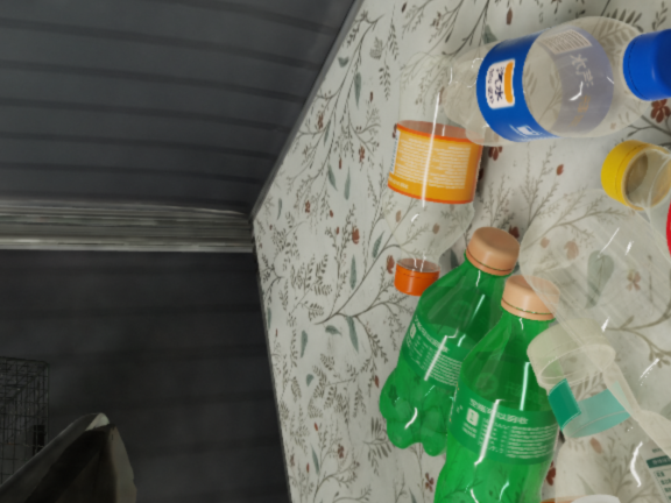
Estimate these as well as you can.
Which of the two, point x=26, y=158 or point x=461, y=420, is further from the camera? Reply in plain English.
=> My answer is point x=26, y=158.
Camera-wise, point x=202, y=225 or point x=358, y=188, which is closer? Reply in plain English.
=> Point x=358, y=188 sits closer.
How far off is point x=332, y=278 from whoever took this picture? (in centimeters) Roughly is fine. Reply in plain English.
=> It's 76 cm away.
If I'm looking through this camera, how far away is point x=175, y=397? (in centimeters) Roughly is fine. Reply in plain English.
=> It's 95 cm away.
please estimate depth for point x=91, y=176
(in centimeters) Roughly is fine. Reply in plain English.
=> 94 cm from the camera.
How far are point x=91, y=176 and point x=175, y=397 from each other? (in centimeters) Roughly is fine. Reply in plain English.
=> Around 28 cm.
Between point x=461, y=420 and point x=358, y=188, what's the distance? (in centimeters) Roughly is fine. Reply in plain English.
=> About 32 cm, straight-line.
